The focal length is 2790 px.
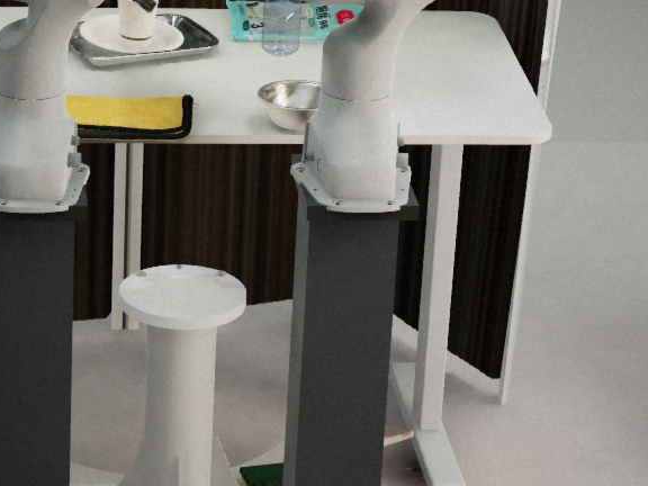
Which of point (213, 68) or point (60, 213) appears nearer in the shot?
point (60, 213)

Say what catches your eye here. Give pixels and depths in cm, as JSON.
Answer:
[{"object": "plastic bottle", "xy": [280, 15], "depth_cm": 459.7}, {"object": "white plate", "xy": [109, 34], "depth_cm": 485.6}, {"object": "yellow towel", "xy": [90, 114], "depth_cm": 450.4}]

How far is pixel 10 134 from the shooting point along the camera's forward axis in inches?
163.59

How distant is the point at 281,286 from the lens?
5518 millimetres

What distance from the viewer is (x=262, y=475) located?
15.416 ft

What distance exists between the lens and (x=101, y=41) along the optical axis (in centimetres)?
482.3

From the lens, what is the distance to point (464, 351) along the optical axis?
5.330 metres

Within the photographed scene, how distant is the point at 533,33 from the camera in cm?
499.8

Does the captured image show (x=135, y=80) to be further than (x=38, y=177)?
Yes

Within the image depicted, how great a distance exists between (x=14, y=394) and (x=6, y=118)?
45.6 cm

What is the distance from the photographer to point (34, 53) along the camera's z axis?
4.129 metres

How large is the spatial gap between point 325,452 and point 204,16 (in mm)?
945

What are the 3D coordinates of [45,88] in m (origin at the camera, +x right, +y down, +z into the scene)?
(-0.415, -0.231, 4.160)

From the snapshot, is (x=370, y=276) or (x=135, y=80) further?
(x=135, y=80)

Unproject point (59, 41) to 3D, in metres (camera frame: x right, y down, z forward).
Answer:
(-0.393, -0.299, 4.136)

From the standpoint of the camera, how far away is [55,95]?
13.708 ft

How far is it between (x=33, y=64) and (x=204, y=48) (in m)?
0.716

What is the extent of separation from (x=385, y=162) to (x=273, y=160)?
47.29 inches
